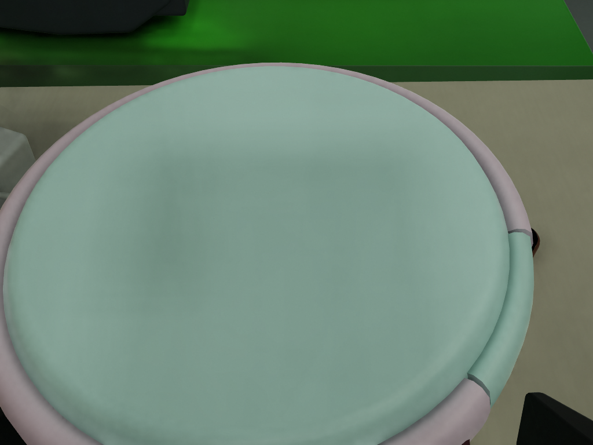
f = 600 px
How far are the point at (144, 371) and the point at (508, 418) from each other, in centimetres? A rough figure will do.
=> 24 cm.
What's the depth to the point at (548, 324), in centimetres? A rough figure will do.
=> 30 cm.
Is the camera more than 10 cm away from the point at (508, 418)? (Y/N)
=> Y.
